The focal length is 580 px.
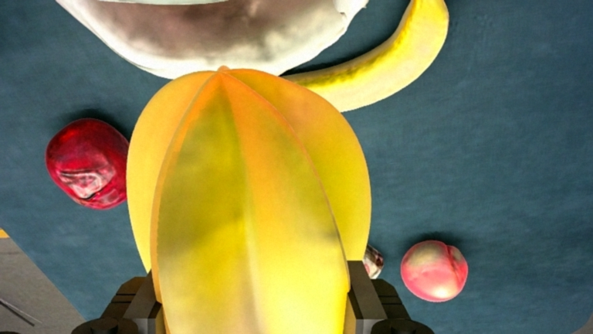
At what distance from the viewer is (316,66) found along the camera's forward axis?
19.22 inches

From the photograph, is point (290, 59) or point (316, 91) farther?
point (316, 91)

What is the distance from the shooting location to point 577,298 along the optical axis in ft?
2.537

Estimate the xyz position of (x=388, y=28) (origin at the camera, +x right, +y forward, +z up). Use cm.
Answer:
(7.3, 45.9, 10.8)

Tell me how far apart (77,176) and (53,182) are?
0.126 meters

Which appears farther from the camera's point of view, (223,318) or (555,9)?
(555,9)

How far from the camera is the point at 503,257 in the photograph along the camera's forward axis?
0.703 meters

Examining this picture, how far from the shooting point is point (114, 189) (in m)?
0.519

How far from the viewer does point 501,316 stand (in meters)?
0.815

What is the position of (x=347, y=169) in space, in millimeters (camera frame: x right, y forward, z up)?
(13, 155, -1)

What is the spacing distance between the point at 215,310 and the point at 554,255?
657 mm

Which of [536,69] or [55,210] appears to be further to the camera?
[55,210]

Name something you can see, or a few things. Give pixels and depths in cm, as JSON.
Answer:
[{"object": "yellow fruit", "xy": [262, 228], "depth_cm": 13.3}, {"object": "pink peach", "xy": [441, 280], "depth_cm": 63.1}, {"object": "dark red fruit", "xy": [75, 156], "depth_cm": 50.1}]

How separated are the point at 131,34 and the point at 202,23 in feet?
0.142

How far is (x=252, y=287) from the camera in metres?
0.141

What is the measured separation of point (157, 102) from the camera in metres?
0.140

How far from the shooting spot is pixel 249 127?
127 millimetres

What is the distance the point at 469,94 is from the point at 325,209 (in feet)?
1.372
